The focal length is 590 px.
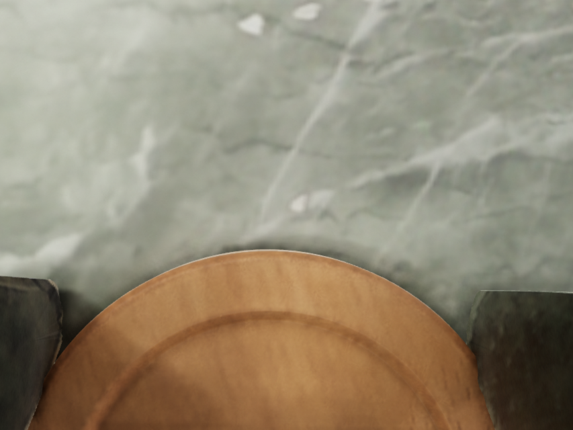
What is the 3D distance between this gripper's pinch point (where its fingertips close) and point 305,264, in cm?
0.7

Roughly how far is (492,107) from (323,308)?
2.04 inches

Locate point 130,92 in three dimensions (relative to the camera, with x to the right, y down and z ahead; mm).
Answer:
(-30, -23, 112)

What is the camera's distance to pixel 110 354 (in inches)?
4.03

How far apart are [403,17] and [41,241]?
82 millimetres

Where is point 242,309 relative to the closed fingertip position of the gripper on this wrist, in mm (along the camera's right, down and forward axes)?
(-4, 6, 0)

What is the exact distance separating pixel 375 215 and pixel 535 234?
32 millimetres

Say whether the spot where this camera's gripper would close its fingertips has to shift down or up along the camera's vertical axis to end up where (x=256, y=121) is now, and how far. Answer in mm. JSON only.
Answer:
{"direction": "up", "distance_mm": 28}

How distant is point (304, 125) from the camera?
0.374ft

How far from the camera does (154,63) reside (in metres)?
0.113

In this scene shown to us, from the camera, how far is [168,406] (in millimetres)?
105

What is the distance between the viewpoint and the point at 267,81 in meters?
0.114

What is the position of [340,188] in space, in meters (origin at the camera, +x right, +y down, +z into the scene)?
(0.010, -0.005, 0.114)

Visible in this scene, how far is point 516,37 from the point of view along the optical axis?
0.117 metres

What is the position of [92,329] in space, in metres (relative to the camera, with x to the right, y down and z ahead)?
(-0.034, 0.020, 0.102)

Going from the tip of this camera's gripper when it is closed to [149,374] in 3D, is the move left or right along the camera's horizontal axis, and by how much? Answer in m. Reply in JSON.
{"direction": "left", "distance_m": 0.021}

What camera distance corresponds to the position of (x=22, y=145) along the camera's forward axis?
111mm

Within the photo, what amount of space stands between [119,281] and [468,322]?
0.066 m

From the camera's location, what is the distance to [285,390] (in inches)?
4.17

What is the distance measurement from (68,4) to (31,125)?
2.4cm

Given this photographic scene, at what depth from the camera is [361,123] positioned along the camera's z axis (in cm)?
11.5

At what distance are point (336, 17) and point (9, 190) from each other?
2.78 inches
